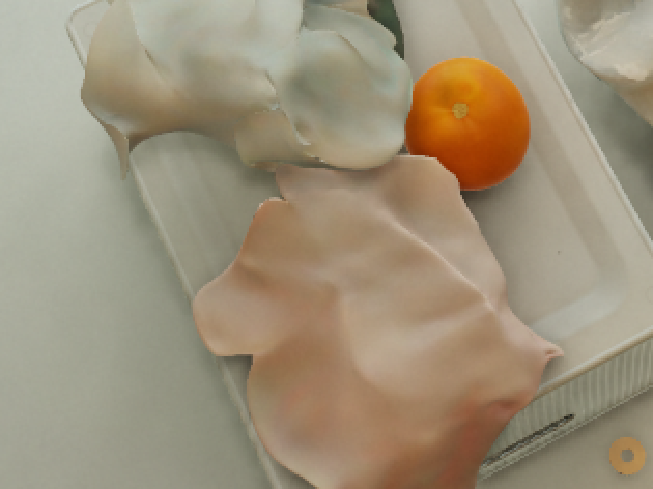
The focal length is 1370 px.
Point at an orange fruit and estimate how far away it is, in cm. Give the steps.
Pixel: (459, 104)
Endpoints: (414, 84), (524, 159)
Span in pixels = √((524 - 414)² + (159 - 84)²) = 133 px
Real span ≈ 7.8 cm
Distance from the camera = focal length × real span / span in pixels = 1370 × 7.8 / 133 = 80.3 cm
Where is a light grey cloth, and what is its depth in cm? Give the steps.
Pixel: (206, 17)
Endpoints: (91, 38), (385, 28)
Span in pixels = √((385 - 91)² + (38 - 28)²) = 294 px
Real span ≈ 16.9 cm
Distance from the camera = focal length × real span / span in pixels = 1370 × 16.9 / 294 = 78.8 cm
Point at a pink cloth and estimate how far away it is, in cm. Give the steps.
Pixel: (403, 309)
Endpoints: (288, 468), (462, 195)
Span in pixels = √((462 - 288)² + (468 - 195)²) = 324 px
Real span ≈ 18.2 cm
Distance from the camera = focal length × real span / span in pixels = 1370 × 18.2 / 324 = 77.0 cm
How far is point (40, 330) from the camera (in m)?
0.97
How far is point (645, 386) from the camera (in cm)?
93.9
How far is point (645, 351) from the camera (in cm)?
83.6
